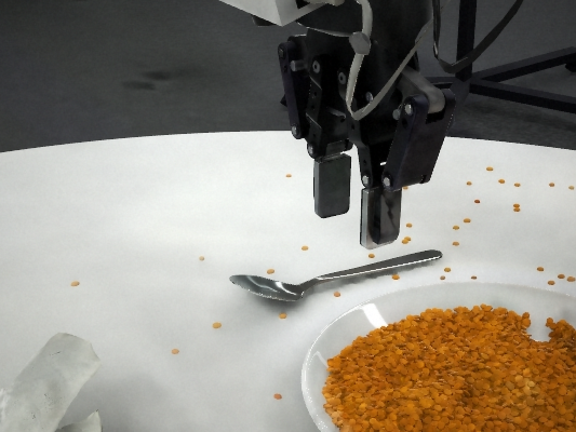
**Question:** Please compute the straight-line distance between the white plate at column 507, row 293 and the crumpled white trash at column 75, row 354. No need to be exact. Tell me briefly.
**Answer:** Roughly 25 centimeters.

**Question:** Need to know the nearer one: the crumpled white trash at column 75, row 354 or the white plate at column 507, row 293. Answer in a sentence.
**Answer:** The crumpled white trash is closer.

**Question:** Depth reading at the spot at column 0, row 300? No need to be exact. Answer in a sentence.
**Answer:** That's 60 centimeters.

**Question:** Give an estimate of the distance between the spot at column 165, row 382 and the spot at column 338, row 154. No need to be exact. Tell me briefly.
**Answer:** Roughly 18 centimeters in a straight line.

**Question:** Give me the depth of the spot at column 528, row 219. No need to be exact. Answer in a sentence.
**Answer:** Its depth is about 70 centimeters.

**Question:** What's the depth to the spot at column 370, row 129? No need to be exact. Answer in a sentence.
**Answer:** That's 56 centimeters.

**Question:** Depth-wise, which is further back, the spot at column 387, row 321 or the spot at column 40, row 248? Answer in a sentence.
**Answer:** The spot at column 40, row 248 is deeper.

